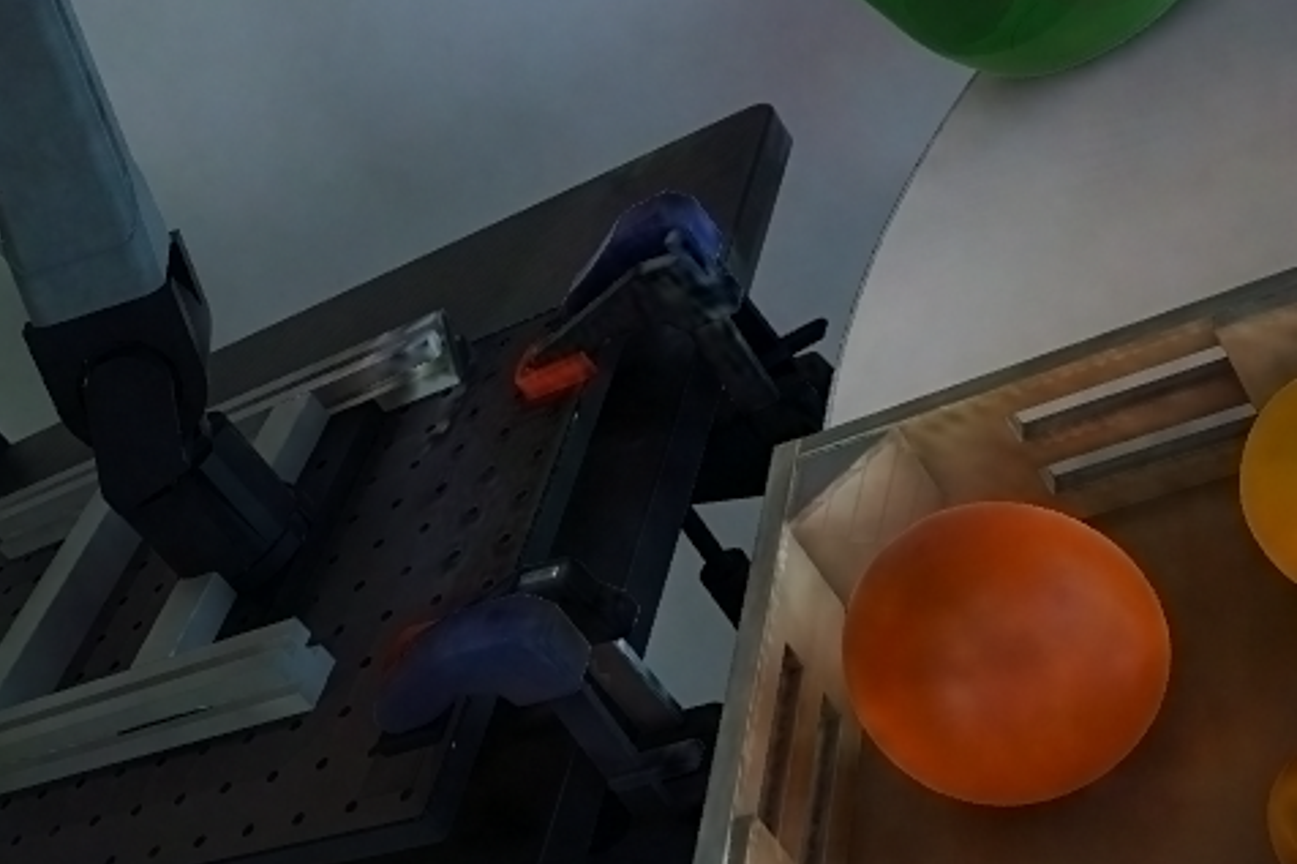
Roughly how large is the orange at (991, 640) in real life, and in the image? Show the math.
Physical size ≈ 6.9 cm
Edges: (891, 540), (1116, 765)
Size in pixels = √((1116 − 891)² + (765 − 540)²) = 318 px
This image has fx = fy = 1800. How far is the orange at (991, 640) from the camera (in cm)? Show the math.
Distance from the camera = focal length × physical size ÷ size in pixels = 1800 × 6.9 ÷ 318 = 39.1 cm
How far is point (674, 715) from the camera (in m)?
0.615
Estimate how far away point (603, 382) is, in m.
0.763
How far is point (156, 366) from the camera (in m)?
0.709
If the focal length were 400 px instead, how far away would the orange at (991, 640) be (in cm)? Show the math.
Distance from the camera = focal length × physical size ÷ size in pixels = 400 × 6.9 ÷ 318 = 8.7 cm
